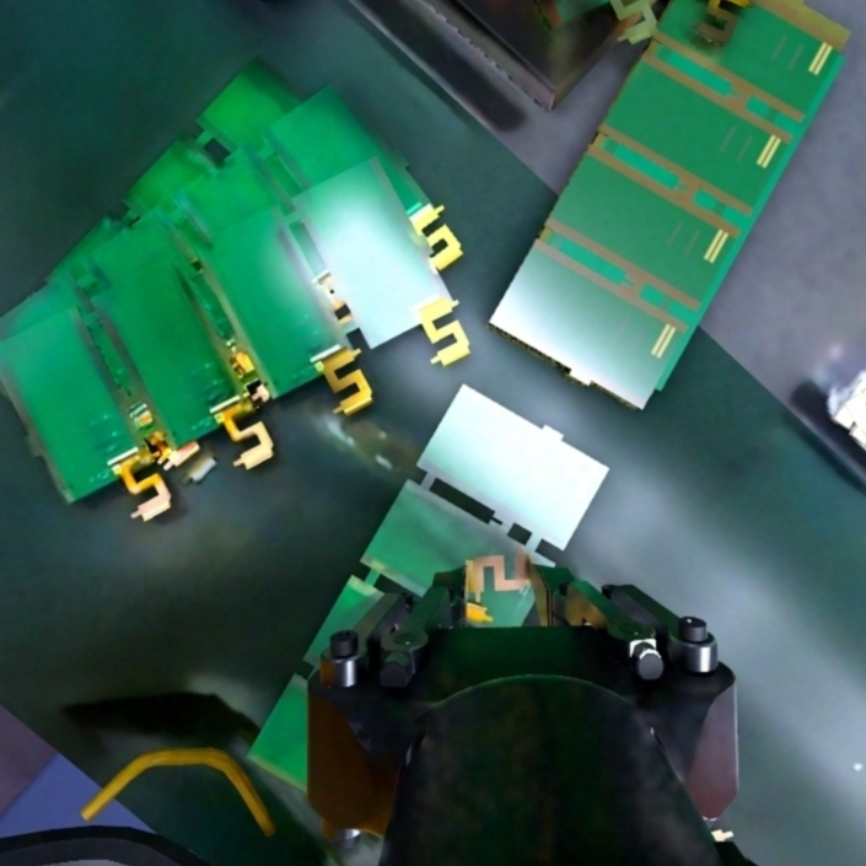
In the gripper's frame, the green circuit board panel @ (335, 148) sits relative to its pointing line, up or down, at 19.5 cm up.
Compared with the jaws, the green circuit board panel @ (335, 148) is off to the left.
The distance from the camera to the green circuit board panel @ (335, 148) is 23.6 cm.
